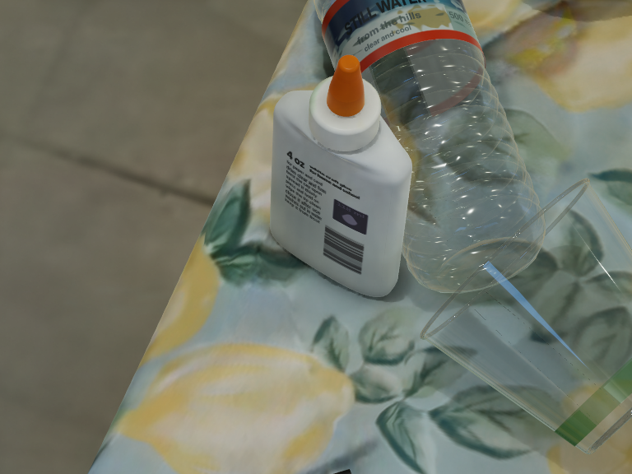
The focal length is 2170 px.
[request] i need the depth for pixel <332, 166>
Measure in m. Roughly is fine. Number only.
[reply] 0.87
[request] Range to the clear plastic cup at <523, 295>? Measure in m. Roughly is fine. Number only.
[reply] 0.85
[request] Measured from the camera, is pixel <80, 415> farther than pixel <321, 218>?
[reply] Yep
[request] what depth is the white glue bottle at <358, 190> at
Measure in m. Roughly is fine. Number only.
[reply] 0.87
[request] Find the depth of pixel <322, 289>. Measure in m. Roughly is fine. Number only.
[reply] 0.94
